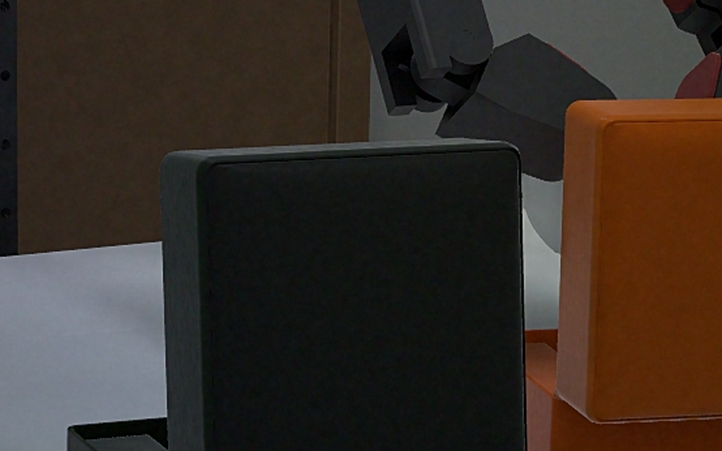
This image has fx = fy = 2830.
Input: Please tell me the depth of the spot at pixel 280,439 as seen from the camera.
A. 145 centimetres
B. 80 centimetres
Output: B
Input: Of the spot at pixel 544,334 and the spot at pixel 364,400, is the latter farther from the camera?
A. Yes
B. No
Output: B
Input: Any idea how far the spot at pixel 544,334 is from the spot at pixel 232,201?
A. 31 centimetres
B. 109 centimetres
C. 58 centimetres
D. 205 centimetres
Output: A
